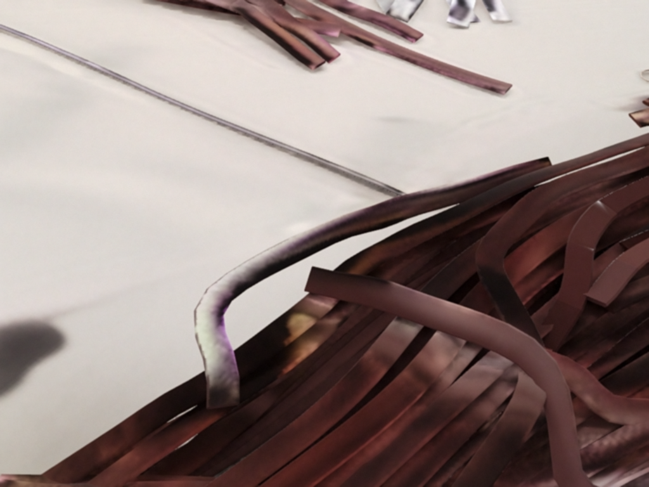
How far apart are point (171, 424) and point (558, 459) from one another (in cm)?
22.7

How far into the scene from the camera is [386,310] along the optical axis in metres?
0.612

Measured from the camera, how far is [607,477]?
1.903ft

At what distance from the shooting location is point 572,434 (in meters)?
0.559

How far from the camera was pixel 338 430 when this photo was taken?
1.815 ft

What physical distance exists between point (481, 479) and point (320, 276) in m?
0.161

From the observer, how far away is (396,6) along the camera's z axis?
103.3cm

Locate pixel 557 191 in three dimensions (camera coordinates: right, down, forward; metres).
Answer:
(0.168, -0.038, 0.700)

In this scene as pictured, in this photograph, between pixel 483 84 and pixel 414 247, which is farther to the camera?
pixel 483 84

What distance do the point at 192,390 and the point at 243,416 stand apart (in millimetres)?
35

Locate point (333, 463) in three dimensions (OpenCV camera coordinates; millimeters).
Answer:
(5, 123, 542)

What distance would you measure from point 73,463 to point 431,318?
9.08 inches

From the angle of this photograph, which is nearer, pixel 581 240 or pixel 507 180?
pixel 581 240

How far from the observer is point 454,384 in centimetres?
58.5

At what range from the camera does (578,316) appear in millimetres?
624

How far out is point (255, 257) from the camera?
0.625 metres

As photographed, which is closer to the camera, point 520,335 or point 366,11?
point 520,335

